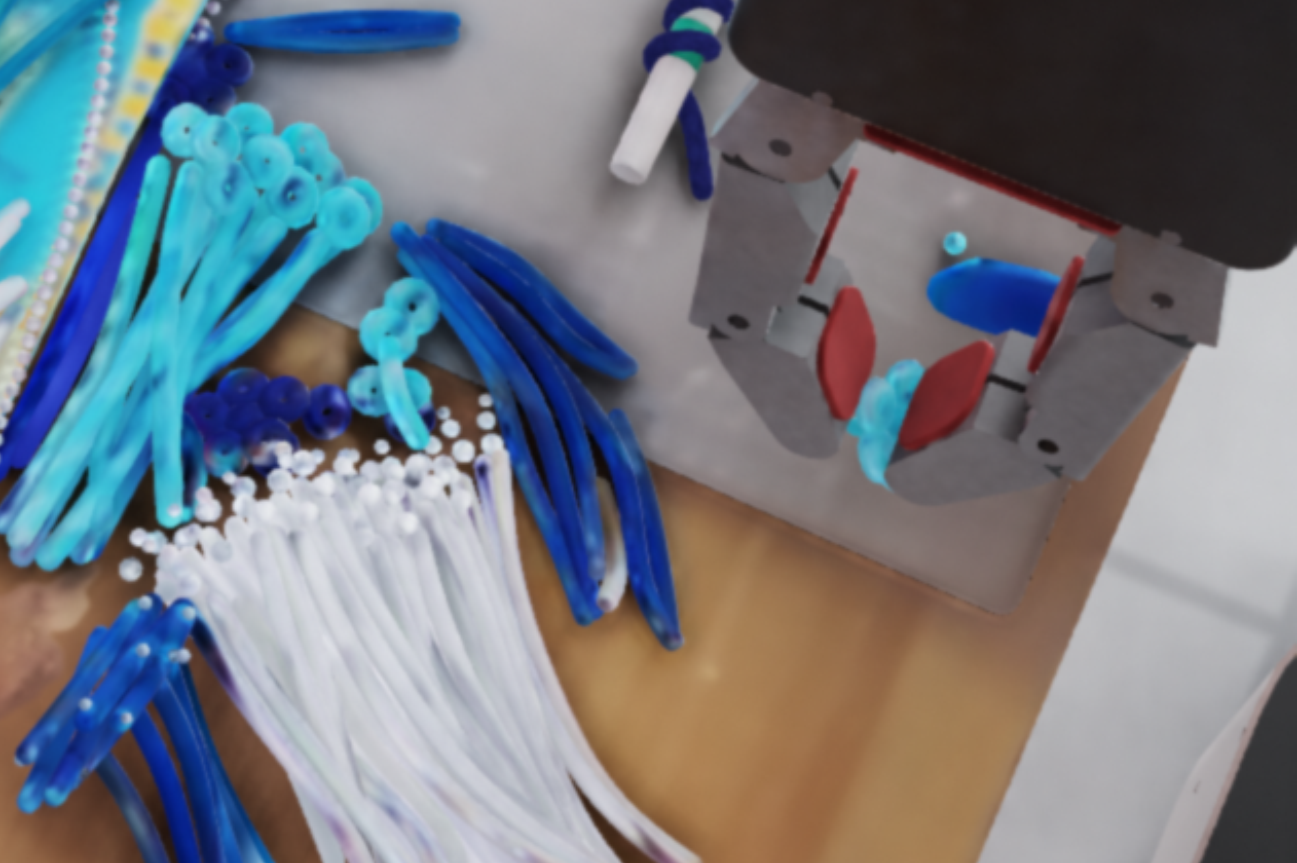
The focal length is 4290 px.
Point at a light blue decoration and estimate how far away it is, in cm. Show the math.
Pixel: (389, 401)
Endpoints: (390, 433), (396, 281)
Size in pixels = √((396 − 390)² + (433 − 281)²) = 152 px
Physical size ≈ 4.4 cm
Depth = focal length × physical size / size in pixels = 4290 × 4.4 / 152 = 124.2 cm
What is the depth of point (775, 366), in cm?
113.3
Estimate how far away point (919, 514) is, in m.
1.220
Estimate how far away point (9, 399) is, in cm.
121.4
